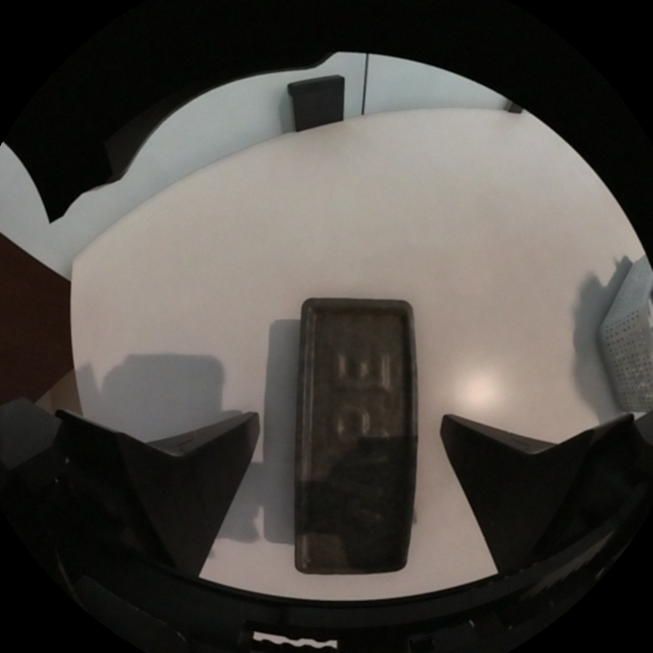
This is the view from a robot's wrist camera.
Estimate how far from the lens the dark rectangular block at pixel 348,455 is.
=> 93 millimeters
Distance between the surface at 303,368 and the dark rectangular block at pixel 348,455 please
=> 39 millimeters
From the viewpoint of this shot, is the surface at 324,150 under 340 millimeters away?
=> yep
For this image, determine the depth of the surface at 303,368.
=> 101 millimeters
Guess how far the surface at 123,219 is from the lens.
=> 174 millimeters
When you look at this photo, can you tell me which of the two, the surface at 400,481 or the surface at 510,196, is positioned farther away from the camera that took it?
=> the surface at 510,196
